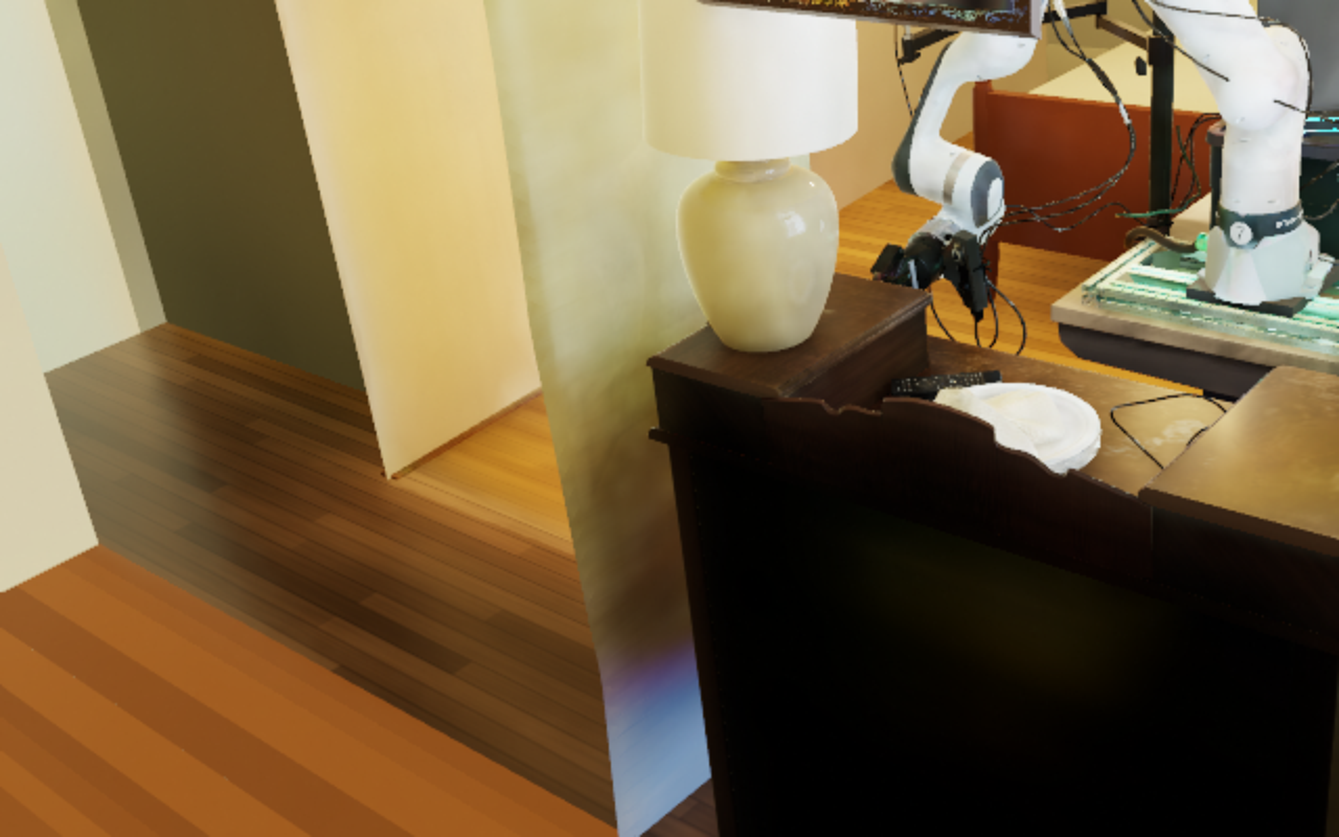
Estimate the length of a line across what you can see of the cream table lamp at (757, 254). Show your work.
True span: about 21.5 cm
Edges: (680, 254), (836, 254)
Span in the image = 836 - 680 = 156 px
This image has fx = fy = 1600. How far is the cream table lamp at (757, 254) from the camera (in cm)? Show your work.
Distance from the camera = focal length * true span / span in the image = 1600 * 21.5 / 156 = 220.5 cm
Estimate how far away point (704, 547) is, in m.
2.400
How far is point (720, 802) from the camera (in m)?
2.644
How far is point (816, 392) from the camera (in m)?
2.224
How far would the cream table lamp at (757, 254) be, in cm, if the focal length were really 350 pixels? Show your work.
Distance from the camera = focal length * true span / span in the image = 350 * 21.5 / 156 = 48.2 cm
